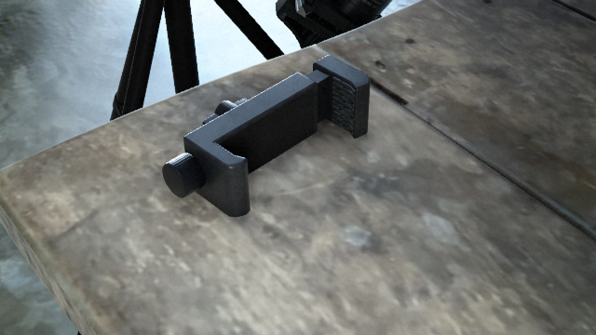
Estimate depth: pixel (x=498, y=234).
37.4 cm, roughly.

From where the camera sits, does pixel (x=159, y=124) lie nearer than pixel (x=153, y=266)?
no

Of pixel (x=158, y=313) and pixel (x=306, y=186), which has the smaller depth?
Pixel (x=158, y=313) is closer.

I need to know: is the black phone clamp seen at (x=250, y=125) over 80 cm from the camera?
no

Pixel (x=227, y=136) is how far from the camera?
I'd say 37.7 cm.

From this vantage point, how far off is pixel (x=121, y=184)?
That's 39.4 cm.

